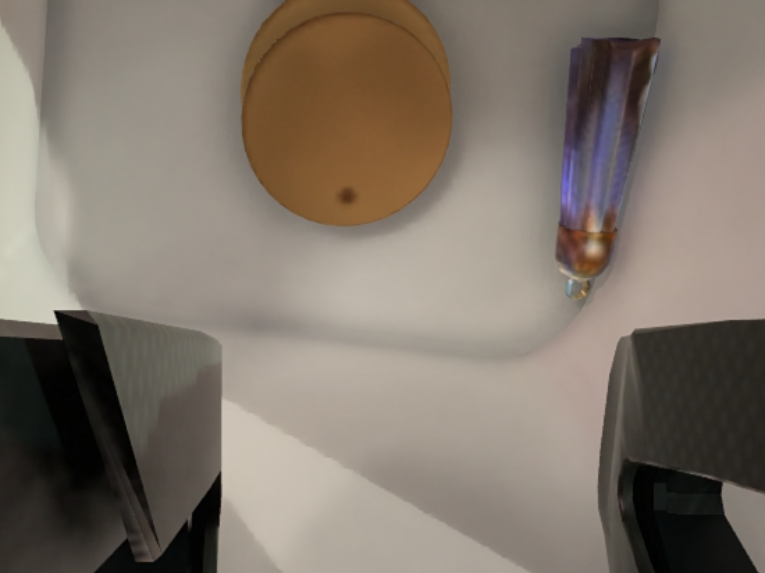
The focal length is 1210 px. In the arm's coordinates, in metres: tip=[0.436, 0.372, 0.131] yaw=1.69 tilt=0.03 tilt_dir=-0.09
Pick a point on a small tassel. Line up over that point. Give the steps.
Small tassel: at (593, 155)
Where the gripper would land: (354, 211)
Offset right in the image ≈ 0.030 m
Offset up in the image ≈ 0.007 m
Image right, in the arm's axes = (cos(yaw), sin(yaw)) = (cos(1.69), sin(1.69)) = (-0.119, 0.993)
Image up, in the arm's axes = (-sin(yaw), cos(yaw)) = (-0.993, -0.119)
Move = offset right × image right + offset up × image up = 0.030 × (-0.119, 0.993) + 0.007 × (-0.993, -0.119) = (-0.011, 0.029) m
Goal = tip + move = (0.436, 0.372) + (-0.011, 0.029) = (0.425, 0.401) m
Distance to move = √((-0.011)² + 0.029²) = 0.031 m
Lined up before moving (within 0.02 m)? 0.031 ≥ 0.02, so no
